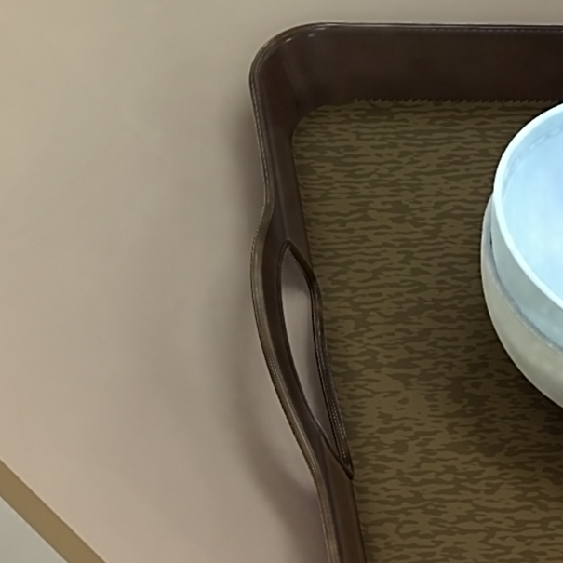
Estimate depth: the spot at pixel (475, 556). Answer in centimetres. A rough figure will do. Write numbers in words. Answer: ninety-seven centimetres
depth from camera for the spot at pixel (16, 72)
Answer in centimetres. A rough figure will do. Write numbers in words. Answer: one hundred nine centimetres
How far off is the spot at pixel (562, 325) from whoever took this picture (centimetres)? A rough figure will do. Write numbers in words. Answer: ninety-five centimetres
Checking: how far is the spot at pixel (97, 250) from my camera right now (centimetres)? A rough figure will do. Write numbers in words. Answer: one hundred four centimetres
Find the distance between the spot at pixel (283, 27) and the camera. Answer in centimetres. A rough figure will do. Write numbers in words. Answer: one hundred thirteen centimetres
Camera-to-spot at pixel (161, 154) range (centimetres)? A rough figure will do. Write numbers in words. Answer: one hundred eight centimetres
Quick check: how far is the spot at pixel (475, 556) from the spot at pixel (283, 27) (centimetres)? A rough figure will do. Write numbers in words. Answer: twenty-four centimetres
